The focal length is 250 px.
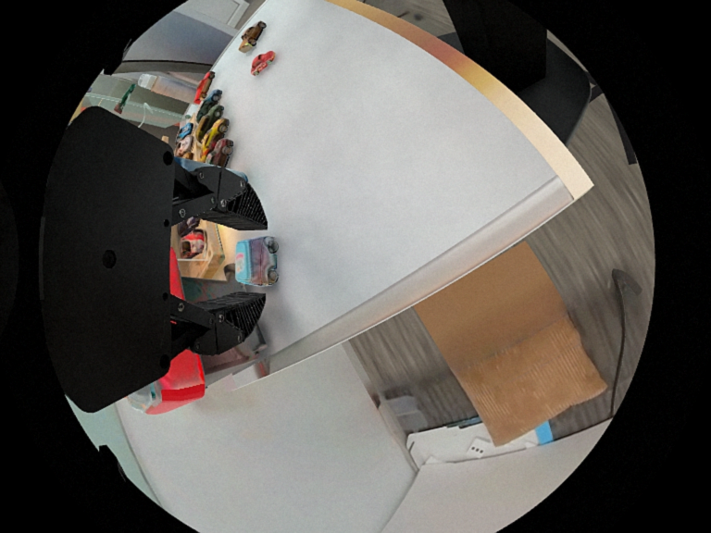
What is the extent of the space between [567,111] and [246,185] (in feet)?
2.230

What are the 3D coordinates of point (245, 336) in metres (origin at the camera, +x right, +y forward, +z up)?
(-0.073, 0.152, -0.046)

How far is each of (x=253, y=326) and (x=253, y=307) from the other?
0.043 feet

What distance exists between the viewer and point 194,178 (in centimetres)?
9.8

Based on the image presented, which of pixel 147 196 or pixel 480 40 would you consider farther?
pixel 480 40

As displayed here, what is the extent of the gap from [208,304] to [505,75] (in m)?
0.639

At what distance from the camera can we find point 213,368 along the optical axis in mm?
167

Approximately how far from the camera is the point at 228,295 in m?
0.169

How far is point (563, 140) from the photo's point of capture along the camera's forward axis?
1.251 ft

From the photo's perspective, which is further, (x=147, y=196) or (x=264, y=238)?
(x=264, y=238)

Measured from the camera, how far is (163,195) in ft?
0.211

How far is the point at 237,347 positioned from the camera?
192 millimetres

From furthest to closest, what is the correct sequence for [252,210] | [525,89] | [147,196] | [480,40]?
[525,89] > [480,40] > [252,210] > [147,196]

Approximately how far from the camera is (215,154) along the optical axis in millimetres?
249

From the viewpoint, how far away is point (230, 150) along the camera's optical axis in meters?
0.255

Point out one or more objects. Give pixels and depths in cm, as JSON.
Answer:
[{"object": "brown toy car", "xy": [249, 41], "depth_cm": 24.9}, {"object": "light blue toy car", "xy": [248, 257], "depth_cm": 18.4}, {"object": "dark red toy car", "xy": [213, 158], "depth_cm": 24.8}]

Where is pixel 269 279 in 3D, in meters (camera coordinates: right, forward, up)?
(-0.070, 0.197, -0.011)
